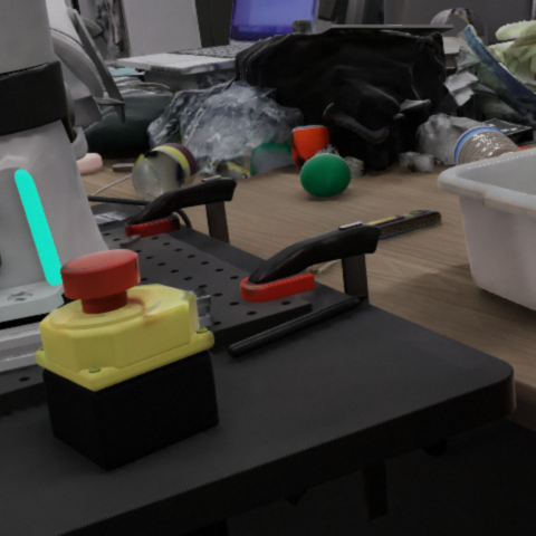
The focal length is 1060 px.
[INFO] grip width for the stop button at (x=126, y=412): 9.3cm
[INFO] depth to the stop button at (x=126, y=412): 52.1cm
